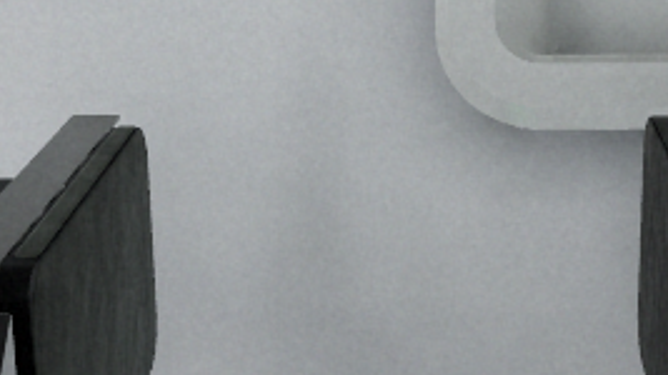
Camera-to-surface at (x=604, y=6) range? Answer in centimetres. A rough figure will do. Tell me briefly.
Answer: The camera is 25 cm from the surface at (x=604, y=6).
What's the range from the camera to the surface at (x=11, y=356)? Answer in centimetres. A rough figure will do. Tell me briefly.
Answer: Around 7 cm.
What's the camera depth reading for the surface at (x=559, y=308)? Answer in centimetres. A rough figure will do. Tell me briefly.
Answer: The surface at (x=559, y=308) sits about 24 cm away.
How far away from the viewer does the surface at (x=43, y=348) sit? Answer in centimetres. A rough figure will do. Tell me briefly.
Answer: Roughly 10 cm from the viewpoint.
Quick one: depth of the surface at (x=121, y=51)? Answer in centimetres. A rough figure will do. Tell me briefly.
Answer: It's about 26 cm away.
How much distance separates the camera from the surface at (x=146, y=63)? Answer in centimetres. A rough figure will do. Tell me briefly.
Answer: The surface at (x=146, y=63) sits about 26 cm away.
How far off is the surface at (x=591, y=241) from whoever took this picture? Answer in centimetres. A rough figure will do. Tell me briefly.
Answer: The camera is 24 cm from the surface at (x=591, y=241).
